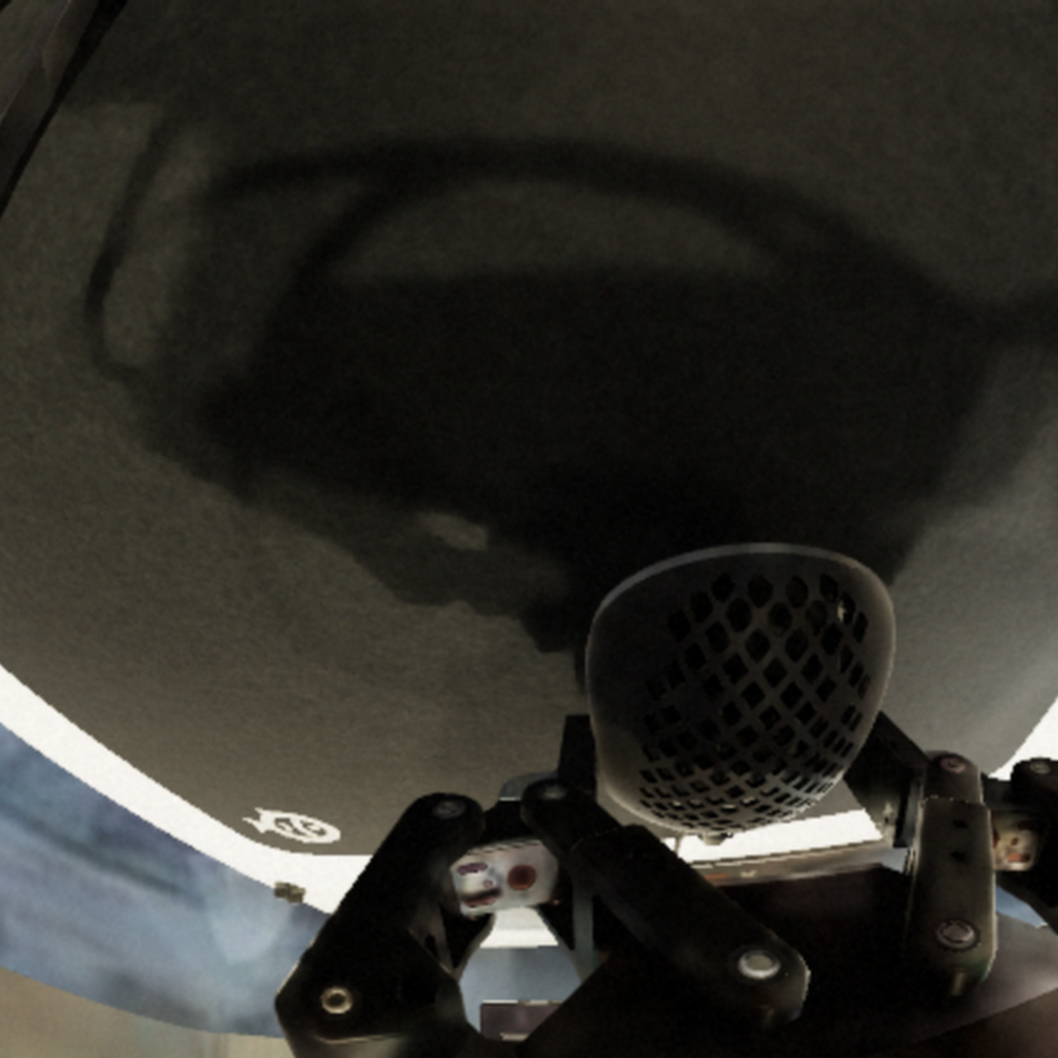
Input: Planning a pinch grasp on the black computer mouse located at (694, 651): how wide is it? Don't use digits.
Output: sixty-two millimetres
